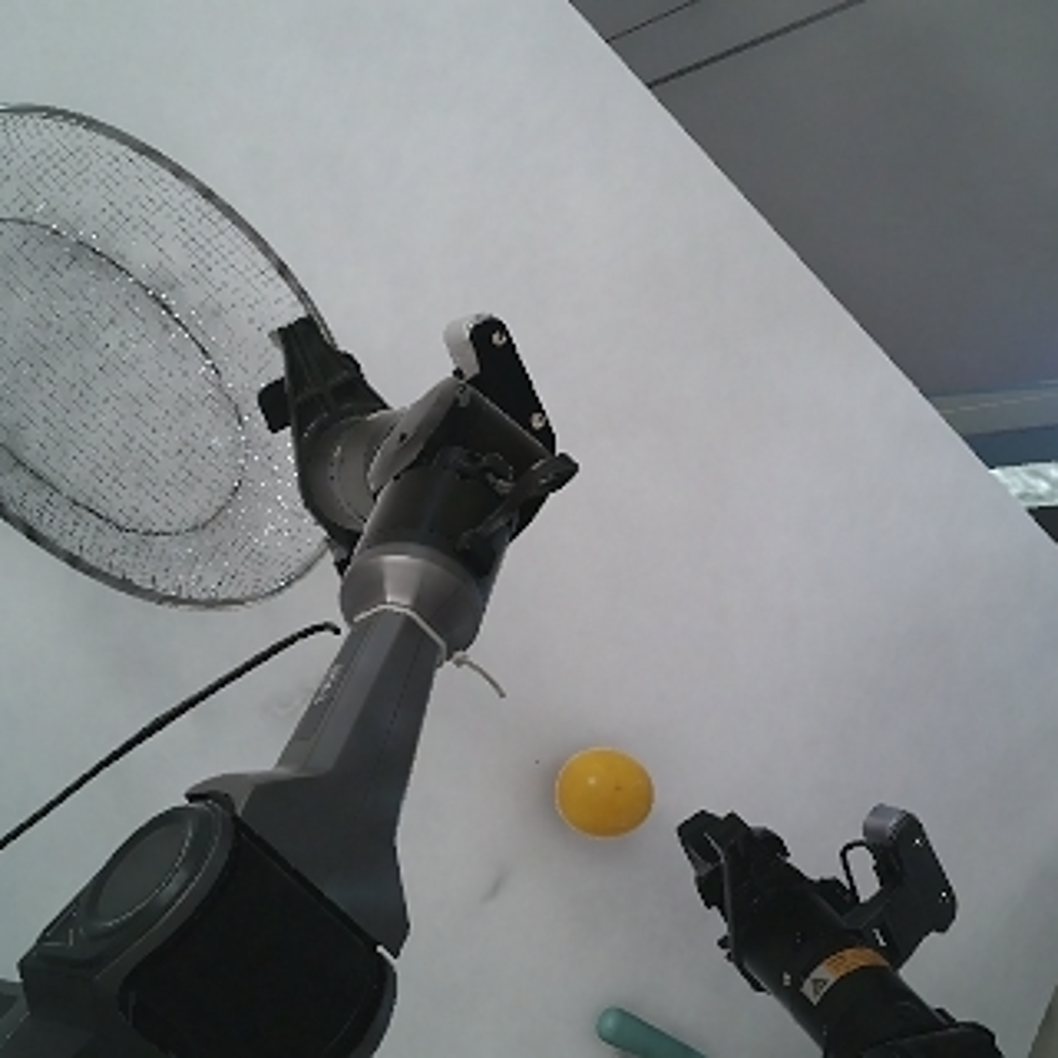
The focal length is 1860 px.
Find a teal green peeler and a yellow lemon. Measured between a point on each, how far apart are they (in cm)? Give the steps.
Teal green peeler: at (613, 1026), depth ≈ 121.6 cm
Yellow lemon: at (619, 798), depth ≈ 118.2 cm
Difference across the image ≈ 15.4 cm
Depth difference = 121.6 - 118.2 = 3.4 cm
Total distance = sqrt(difference across the image^2 + depth difference^2) = sqrt(15.4^2 + 3.4^2) = 15.8 cm
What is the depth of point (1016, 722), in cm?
149.6
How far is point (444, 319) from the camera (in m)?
1.196
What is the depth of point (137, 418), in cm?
106.7
